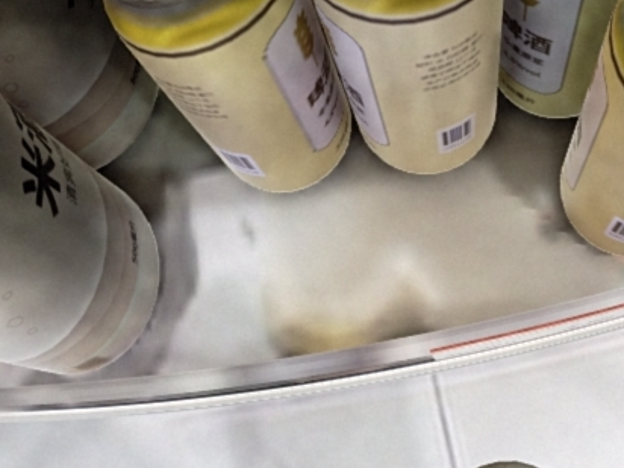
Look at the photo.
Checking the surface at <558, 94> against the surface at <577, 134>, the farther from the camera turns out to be the surface at <558, 94>.
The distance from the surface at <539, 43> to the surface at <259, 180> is 14 centimetres.
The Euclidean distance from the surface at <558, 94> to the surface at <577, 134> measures 5 centimetres.
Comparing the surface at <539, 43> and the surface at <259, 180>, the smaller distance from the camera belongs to the surface at <539, 43>.
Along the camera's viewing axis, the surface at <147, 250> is 31 centimetres out.
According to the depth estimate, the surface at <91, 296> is 26 centimetres from the camera.
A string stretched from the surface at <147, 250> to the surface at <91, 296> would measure 5 centimetres.
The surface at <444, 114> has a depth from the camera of 24 centimetres.
